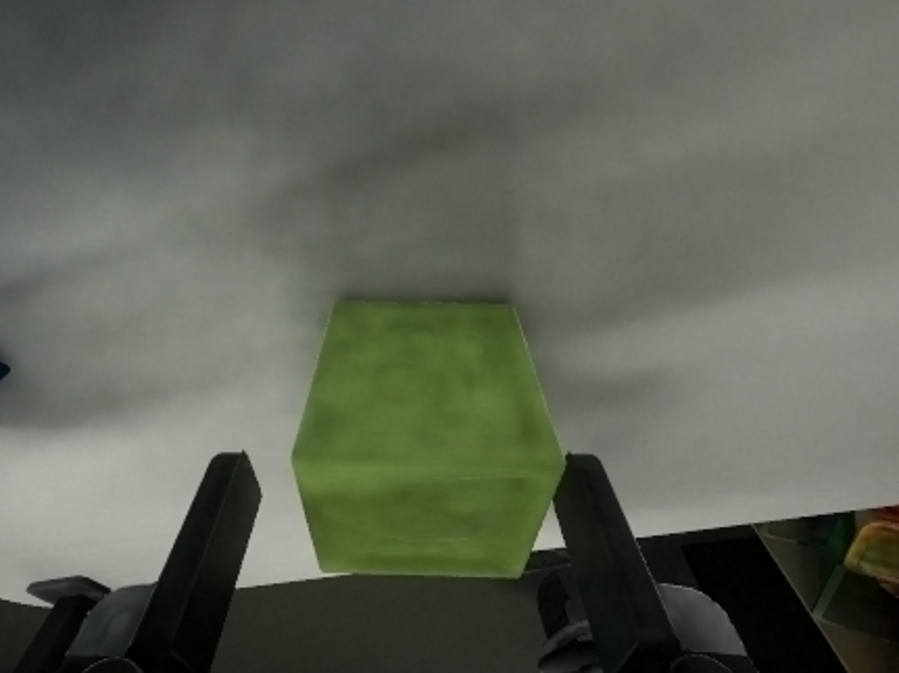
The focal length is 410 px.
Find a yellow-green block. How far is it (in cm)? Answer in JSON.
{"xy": [439, 428], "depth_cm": 8.7}
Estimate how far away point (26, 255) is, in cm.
11.6
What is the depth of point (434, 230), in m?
0.109
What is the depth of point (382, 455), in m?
0.080
